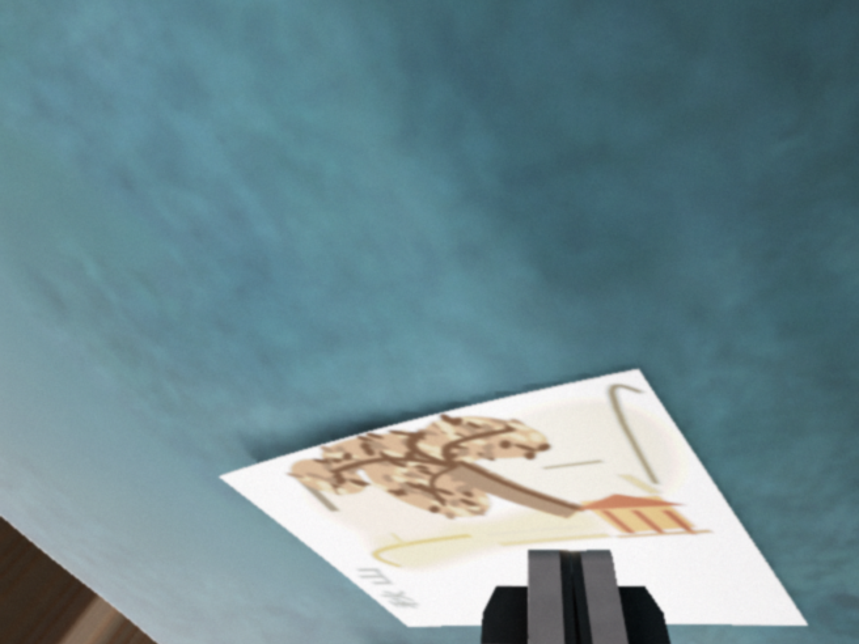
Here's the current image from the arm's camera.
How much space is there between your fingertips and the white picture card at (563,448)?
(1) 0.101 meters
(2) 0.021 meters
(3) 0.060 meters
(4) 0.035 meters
3

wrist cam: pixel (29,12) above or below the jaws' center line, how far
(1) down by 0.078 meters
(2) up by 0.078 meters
2

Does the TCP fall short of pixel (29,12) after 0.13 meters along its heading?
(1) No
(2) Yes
1

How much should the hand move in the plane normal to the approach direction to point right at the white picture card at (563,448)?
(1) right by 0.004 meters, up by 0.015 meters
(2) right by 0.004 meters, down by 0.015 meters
2

